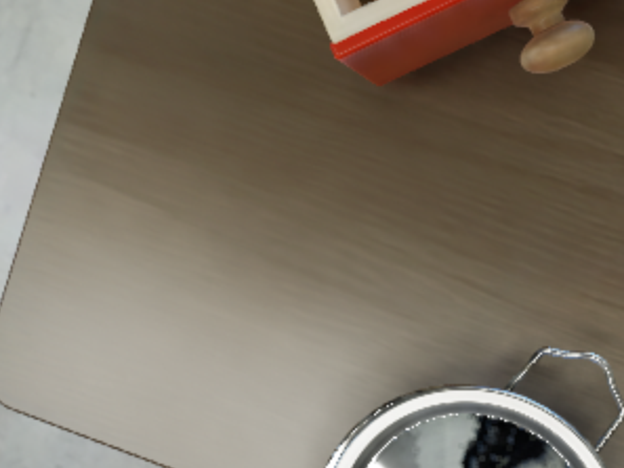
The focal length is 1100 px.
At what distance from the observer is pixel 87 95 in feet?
1.34

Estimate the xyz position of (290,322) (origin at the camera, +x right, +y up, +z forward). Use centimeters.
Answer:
(-0.7, -3.2, 39.4)

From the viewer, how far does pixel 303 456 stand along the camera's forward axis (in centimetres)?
39.4

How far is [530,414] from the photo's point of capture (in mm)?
344

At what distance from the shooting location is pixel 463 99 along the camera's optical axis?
0.38 metres

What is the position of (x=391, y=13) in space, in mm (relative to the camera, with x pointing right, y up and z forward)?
(21, 58, 290)

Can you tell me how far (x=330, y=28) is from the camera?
29.3 cm

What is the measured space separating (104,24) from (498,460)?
8.30 inches

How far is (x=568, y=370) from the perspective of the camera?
0.38 m

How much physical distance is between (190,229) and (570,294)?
138 millimetres

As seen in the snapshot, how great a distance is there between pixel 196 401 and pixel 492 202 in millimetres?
129

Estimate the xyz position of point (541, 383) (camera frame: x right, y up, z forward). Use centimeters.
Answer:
(8.0, -5.2, 37.8)

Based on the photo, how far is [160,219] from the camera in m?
0.40

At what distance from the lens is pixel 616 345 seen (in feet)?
1.22

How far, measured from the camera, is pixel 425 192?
0.39 meters
